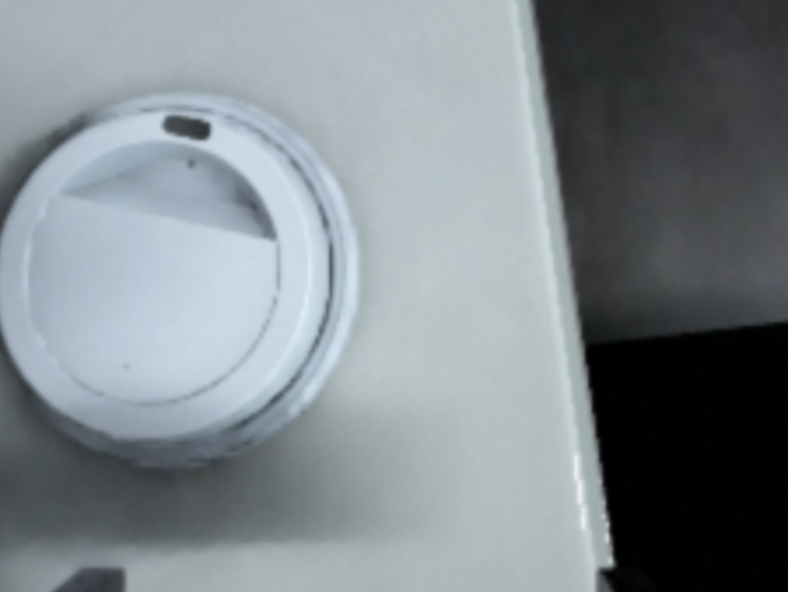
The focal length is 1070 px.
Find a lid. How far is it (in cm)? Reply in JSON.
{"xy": [246, 317], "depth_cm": 24.4}
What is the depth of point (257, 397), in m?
0.243
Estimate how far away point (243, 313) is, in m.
0.244
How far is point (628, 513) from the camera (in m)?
1.059
